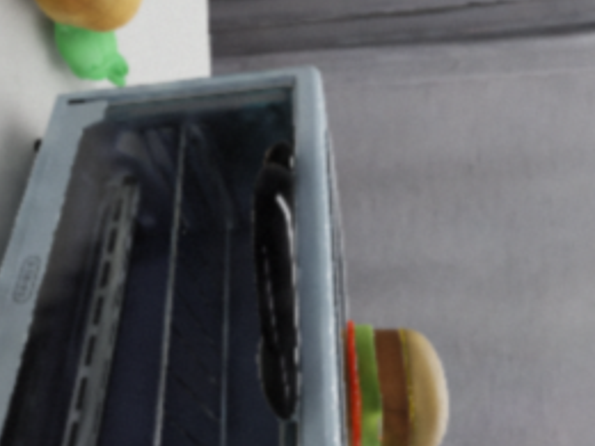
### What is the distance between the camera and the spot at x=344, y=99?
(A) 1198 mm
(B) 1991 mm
(A) 1198 mm

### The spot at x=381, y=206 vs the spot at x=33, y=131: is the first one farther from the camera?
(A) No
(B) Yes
(B) Yes

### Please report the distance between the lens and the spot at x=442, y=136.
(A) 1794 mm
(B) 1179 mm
(B) 1179 mm

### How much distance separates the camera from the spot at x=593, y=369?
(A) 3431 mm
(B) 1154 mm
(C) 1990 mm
(B) 1154 mm

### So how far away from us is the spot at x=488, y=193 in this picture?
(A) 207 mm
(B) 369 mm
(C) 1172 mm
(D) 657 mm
(C) 1172 mm

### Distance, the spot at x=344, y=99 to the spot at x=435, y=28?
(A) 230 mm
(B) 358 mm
(A) 230 mm

